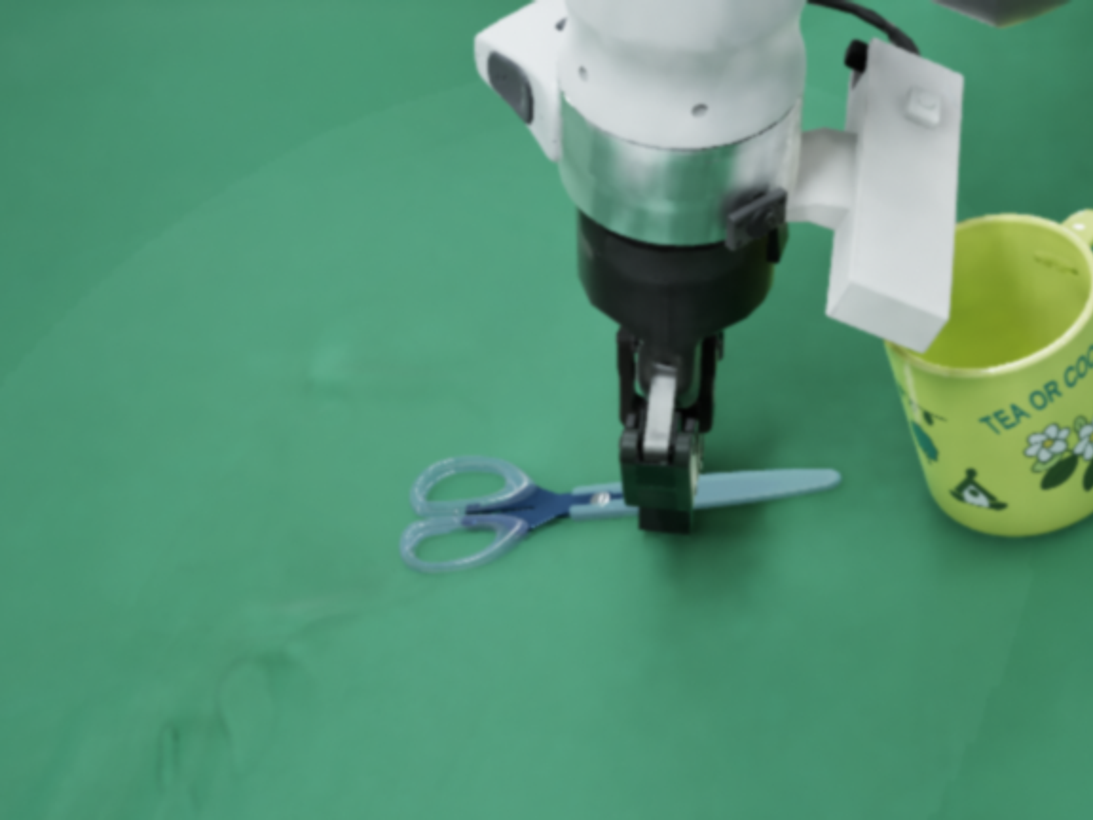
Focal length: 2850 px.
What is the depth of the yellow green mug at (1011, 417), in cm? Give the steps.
Real span ≈ 12.5 cm
Opposite edges: (1011, 214), (1011, 537)
Span in pixels = 537 - 214 = 323 px
Depth = focal length × real span / span in pixels = 2850 × 12.5 / 323 = 110.3 cm
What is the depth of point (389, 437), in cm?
124.4
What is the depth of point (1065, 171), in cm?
124.9
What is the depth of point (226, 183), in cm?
139.8
